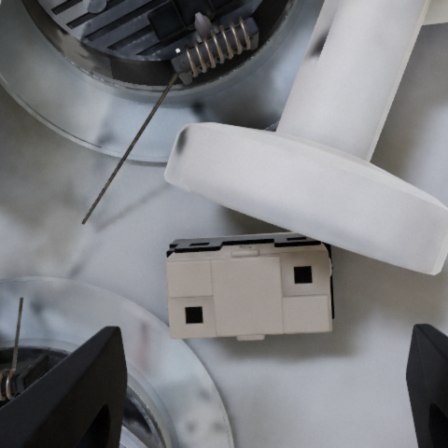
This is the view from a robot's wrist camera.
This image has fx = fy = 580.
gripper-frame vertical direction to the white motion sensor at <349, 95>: Up.
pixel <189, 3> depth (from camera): 5.5 inches.
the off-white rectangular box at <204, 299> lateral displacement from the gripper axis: 0.6 inches left.
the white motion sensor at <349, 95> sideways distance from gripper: 0.7 inches right.
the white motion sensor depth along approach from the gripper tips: 1.4 inches.
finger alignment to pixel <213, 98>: 0.5 inches left / 1.0 inches up.
